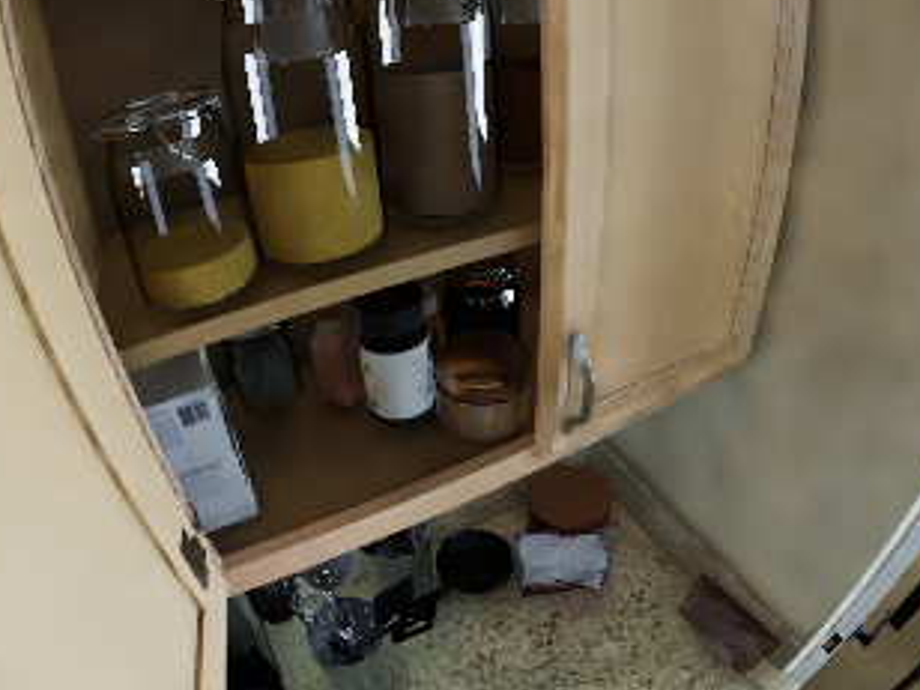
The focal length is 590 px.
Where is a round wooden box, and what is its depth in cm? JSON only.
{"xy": [497, 374], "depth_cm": 60.5}
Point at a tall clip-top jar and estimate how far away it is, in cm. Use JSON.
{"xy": [333, 162], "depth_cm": 39.7}
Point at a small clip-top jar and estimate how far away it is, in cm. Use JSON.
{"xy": [186, 150], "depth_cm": 34.3}
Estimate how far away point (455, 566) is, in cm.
107.6
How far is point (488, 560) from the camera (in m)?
1.081
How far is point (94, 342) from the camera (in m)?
0.327
